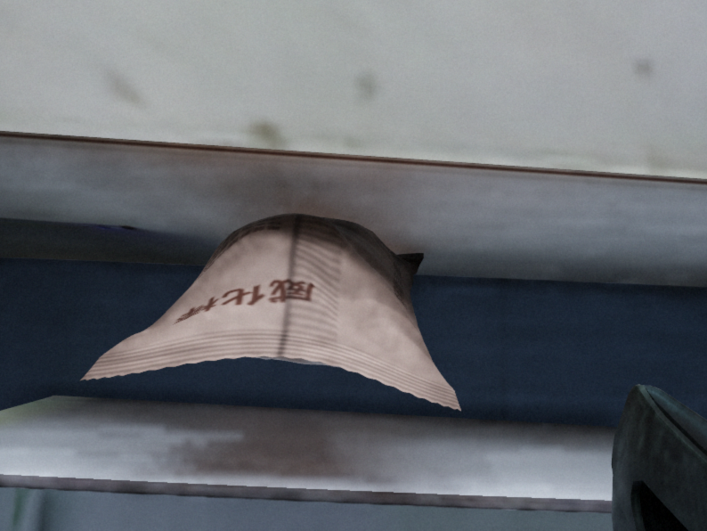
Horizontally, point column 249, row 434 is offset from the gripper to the left.
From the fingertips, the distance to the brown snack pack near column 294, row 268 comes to 3.8cm.
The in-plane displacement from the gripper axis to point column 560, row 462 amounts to 5.5cm right and 5.6cm down.
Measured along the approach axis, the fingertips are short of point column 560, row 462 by 4.1cm.
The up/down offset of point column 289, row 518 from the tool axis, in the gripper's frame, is 12.9cm down.
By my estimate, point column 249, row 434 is 17.7cm from the camera.
